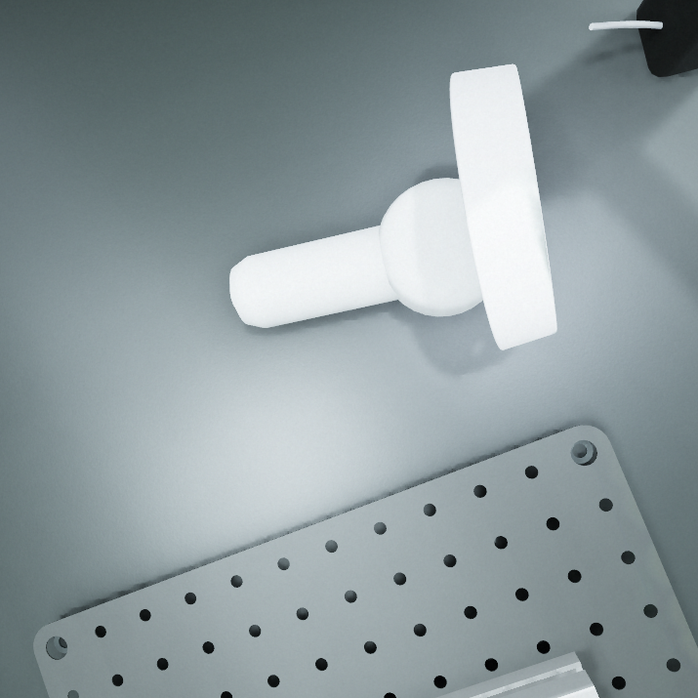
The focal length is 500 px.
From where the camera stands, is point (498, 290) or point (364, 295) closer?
Point (498, 290) is nearer.
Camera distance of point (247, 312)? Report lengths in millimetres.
About 236 mm.
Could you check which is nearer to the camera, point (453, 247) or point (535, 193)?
Point (535, 193).
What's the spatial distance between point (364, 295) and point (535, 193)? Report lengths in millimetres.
I'd say 100 mm.
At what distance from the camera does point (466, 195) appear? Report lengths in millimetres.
About 149 mm.
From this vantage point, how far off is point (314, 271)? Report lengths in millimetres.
Close to 227 mm.
